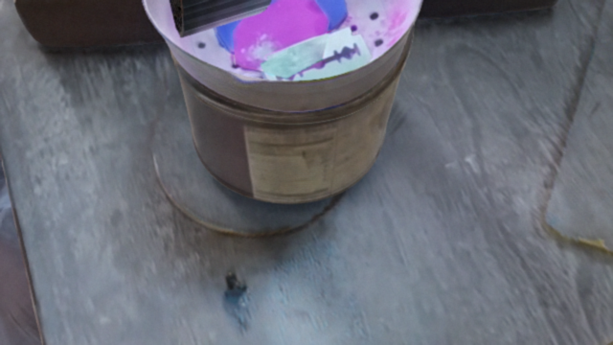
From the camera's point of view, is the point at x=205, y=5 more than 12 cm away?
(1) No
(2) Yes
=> 2
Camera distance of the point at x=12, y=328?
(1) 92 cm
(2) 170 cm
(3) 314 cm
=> 1
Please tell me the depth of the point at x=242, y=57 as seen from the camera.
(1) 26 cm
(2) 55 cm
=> 1
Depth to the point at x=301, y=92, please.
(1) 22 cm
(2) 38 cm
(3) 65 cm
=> 1
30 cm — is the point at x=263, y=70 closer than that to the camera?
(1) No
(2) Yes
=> 2
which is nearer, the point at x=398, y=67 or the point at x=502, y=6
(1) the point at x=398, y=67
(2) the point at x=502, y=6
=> 1
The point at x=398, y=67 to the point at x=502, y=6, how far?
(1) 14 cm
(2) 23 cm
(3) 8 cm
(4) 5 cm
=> 1
